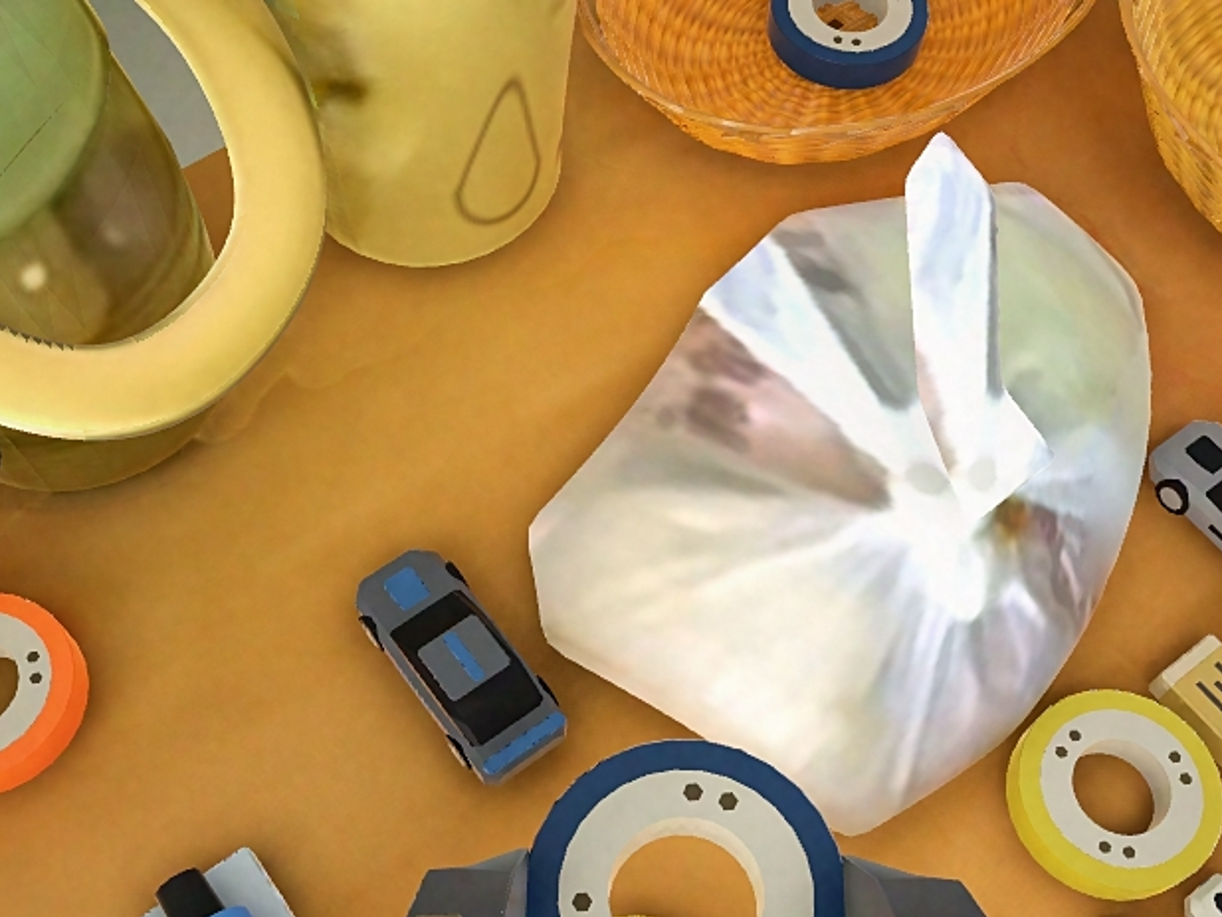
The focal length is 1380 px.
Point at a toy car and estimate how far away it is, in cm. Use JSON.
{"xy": [444, 654], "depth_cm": 34.9}
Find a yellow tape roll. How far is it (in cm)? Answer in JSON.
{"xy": [1056, 832], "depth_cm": 34.4}
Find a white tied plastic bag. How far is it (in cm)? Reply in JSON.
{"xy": [874, 414], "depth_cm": 34.1}
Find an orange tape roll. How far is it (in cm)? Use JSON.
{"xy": [0, 745], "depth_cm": 34.5}
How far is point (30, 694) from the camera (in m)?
0.351
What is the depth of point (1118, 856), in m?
0.341
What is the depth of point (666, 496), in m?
0.355
